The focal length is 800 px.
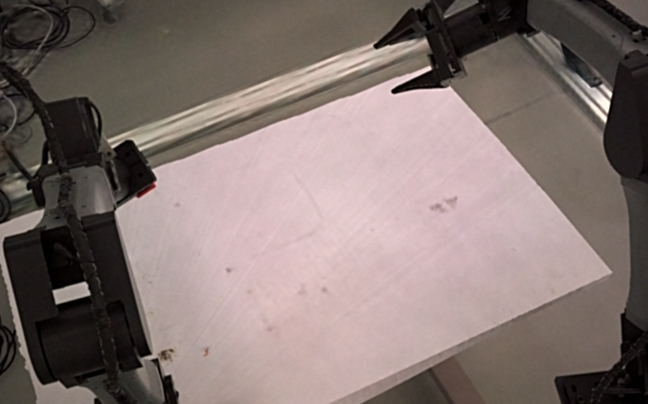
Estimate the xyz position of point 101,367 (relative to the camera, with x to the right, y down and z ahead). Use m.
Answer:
(-0.184, 0.137, 0.665)

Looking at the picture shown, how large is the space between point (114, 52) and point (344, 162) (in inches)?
51.73

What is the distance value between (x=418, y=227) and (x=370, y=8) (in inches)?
56.33

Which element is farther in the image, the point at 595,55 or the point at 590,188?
the point at 590,188

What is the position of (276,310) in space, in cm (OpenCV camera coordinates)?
(-6.7, 15.3, 112.9)

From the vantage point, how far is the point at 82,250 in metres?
0.61

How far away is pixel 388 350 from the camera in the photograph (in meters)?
1.08

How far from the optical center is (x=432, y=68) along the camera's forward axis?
1.16 metres

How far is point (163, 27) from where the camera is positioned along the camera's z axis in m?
2.46

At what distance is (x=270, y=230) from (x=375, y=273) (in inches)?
6.89

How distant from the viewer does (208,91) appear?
2271 mm

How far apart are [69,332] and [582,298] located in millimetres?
1419

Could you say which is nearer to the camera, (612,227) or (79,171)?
(79,171)

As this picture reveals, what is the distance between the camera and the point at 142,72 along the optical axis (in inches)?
91.55

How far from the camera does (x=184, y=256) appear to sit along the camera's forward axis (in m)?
1.19

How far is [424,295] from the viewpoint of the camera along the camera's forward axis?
1.14 m

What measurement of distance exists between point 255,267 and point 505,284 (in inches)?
14.35

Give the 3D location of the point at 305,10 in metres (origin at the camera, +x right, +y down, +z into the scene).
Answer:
(-0.058, -0.595, 2.496)

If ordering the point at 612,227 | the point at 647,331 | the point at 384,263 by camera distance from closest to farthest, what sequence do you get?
the point at 647,331
the point at 384,263
the point at 612,227

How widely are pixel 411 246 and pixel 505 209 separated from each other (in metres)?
0.17

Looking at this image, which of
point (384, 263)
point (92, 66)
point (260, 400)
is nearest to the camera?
point (260, 400)

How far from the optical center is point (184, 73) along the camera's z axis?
232.1 cm
